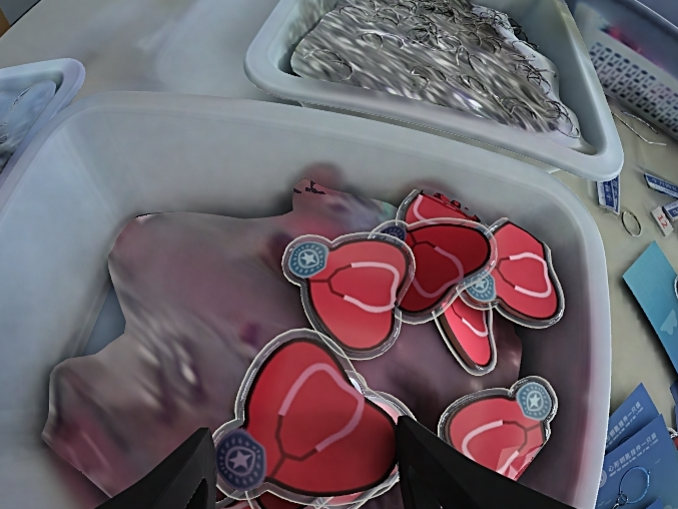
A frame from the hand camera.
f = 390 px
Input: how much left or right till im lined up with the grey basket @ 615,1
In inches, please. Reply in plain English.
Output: Measured sideways from the fingers, the position of the grey basket @ 615,1 is 12 in right.
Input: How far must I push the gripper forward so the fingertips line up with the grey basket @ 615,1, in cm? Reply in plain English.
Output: Along the gripper's pointing direction, the grey basket @ 615,1 lies ahead of the fingertips by 21 cm.
